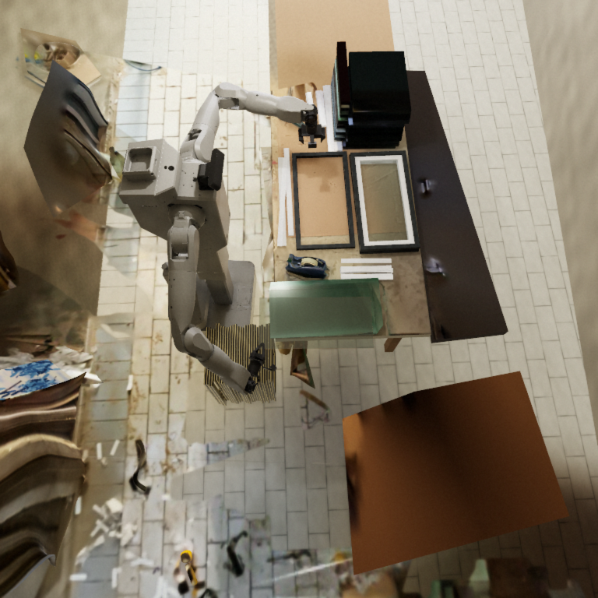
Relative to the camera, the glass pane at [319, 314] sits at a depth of 2.67 meters.
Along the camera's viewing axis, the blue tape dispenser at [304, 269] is 2.77 meters out.
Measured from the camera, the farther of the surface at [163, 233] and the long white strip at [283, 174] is the long white strip at [283, 174].
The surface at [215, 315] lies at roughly 3.40 meters from the camera.
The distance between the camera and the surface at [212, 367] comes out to 2.34 meters.
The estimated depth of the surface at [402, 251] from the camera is 2.85 meters.
